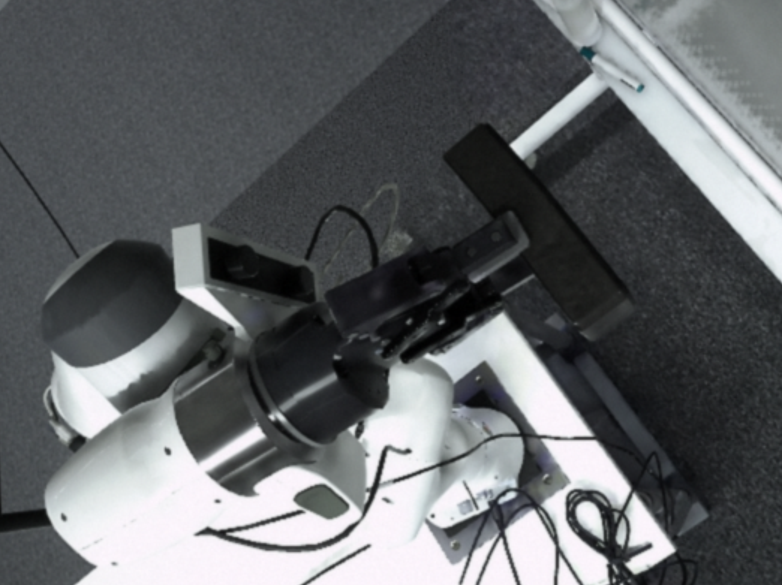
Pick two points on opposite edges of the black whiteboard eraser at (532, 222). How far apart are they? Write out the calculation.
Physical size ≈ 12.7 cm
Endpoints: (462, 136), (615, 325)
Size in pixels = √((615 − 462)² + (325 − 136)²) = 243 px
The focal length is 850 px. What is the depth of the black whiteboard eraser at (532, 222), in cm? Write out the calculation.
Depth = focal length × physical size / size in pixels = 850 × 12.7 / 243 = 44.4 cm
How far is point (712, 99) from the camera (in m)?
1.128
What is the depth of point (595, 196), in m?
2.208
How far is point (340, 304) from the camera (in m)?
0.423
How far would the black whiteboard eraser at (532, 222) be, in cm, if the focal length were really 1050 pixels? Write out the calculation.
Depth = focal length × physical size / size in pixels = 1050 × 12.7 / 243 = 54.9 cm
